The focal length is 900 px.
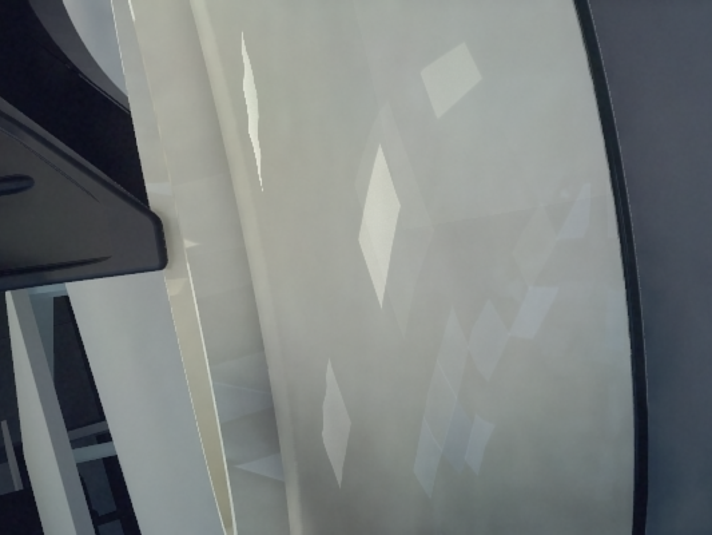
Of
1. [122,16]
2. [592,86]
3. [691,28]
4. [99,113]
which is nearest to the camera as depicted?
[592,86]

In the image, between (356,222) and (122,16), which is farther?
(122,16)

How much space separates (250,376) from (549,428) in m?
0.037

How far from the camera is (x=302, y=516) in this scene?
10.4 centimetres

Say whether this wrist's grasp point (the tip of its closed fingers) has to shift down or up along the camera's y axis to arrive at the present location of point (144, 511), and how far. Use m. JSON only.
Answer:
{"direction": "down", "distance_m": 0.146}

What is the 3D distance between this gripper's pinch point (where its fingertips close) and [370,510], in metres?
0.005

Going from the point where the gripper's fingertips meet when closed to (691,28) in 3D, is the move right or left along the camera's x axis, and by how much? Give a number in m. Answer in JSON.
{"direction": "right", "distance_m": 0.041}

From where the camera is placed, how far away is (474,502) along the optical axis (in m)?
0.084

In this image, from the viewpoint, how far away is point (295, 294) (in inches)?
3.48

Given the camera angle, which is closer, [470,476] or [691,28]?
[470,476]

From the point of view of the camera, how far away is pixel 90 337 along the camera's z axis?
2.206ft

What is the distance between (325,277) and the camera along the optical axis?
0.277ft

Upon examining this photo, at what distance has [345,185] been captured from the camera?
0.264 ft

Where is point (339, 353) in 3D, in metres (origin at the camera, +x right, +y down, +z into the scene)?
(-0.002, 0.008, 0.086)

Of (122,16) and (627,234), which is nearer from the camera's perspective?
(627,234)

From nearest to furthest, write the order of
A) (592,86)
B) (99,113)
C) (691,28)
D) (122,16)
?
(592,86), (691,28), (122,16), (99,113)

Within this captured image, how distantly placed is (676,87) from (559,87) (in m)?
0.045

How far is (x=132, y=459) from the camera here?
2.010 ft

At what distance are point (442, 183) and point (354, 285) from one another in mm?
13

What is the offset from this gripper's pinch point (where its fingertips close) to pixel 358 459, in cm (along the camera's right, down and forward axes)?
(0.0, -0.2, 0.2)

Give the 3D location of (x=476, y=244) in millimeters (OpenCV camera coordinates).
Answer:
(10, -2, 77)

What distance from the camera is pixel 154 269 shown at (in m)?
0.203

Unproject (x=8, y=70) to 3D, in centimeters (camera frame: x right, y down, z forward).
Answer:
(-10.4, -5.9, 26.9)

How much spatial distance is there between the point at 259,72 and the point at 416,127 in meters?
0.019

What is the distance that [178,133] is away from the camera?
10.1cm

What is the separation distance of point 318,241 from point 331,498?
0.029 meters
